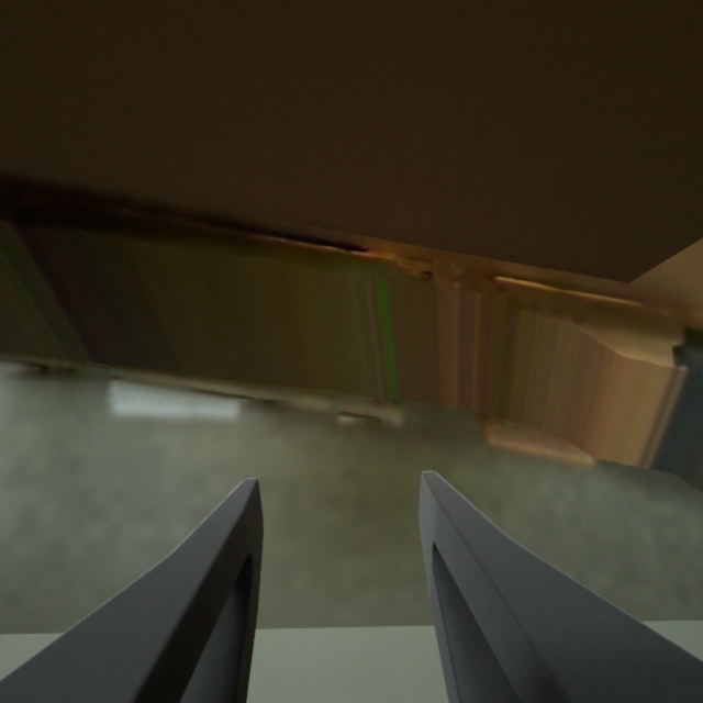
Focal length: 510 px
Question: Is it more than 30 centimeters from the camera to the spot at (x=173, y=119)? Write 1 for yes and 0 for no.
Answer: 1

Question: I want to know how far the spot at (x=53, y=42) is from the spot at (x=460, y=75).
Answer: 30.7 centimeters

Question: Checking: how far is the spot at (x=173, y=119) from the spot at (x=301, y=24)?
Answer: 15.7 centimeters

